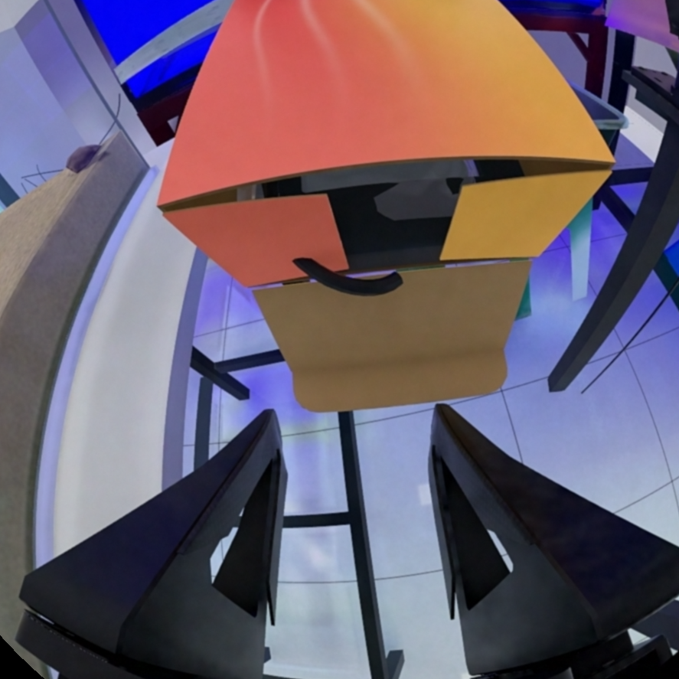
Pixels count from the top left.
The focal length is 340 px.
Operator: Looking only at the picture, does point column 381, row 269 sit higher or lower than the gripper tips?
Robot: In the picture, point column 381, row 269 appears higher than the gripper tips.
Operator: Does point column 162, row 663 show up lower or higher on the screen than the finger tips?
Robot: In the picture, point column 162, row 663 appears lower than the finger tips.
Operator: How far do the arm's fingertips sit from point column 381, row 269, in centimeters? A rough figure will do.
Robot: The Euclidean distance from the gripper fingertips to point column 381, row 269 is 5 centimeters.
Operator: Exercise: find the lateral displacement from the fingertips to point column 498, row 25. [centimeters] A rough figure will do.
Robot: Laterally, point column 498, row 25 lies away from the gripper tips by 3 centimeters right.
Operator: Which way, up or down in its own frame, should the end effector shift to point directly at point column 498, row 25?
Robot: In the gripper's frame, pointing straight at point column 498, row 25 requires the gripper to move up.
